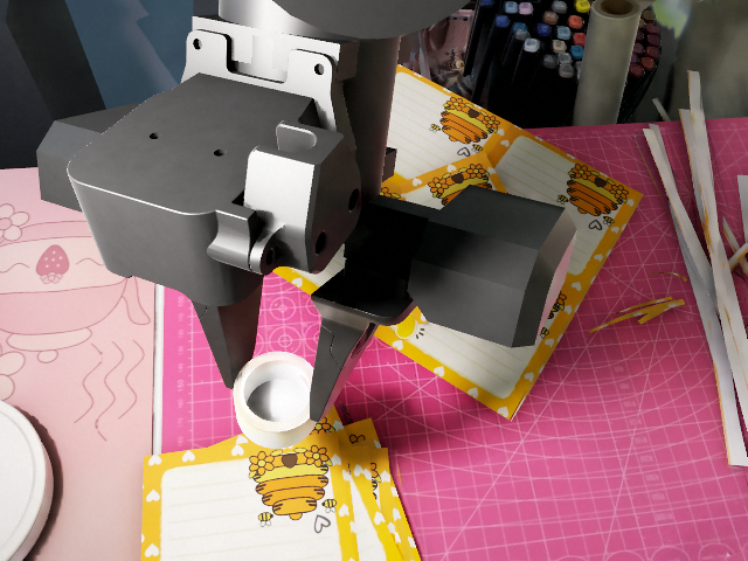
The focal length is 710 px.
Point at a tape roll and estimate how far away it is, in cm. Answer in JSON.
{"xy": [278, 426], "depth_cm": 27.3}
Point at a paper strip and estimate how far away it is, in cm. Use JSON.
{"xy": [663, 167], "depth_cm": 46.6}
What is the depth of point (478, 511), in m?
0.36
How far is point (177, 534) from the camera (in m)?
0.33
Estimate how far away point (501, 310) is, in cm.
19.8
